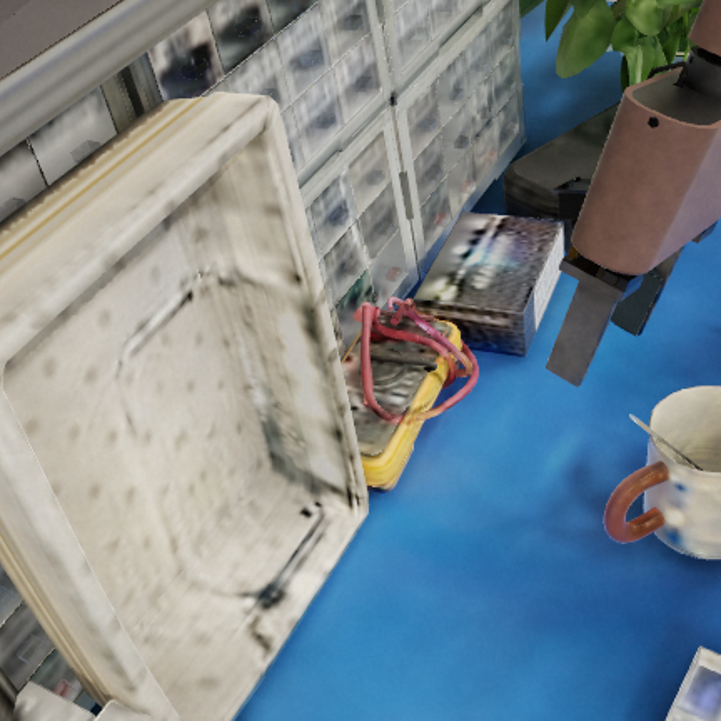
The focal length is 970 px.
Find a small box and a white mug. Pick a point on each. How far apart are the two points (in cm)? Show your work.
Small box: pixel (481, 284), depth ~ 85.5 cm
White mug: pixel (700, 514), depth ~ 63.0 cm
Gap across the image ~ 20.0 cm
Depth gap = 85.5 - 63.0 = 22.5 cm
Straight-line distance = sqrt(gap across the image**2 + depth gap**2) = sqrt(20.0**2 + 22.5**2) = 30.1 cm
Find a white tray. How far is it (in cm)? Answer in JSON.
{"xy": [97, 334], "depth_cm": 56.1}
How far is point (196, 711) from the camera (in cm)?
62.6
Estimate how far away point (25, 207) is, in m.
0.50
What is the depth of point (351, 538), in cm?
72.9
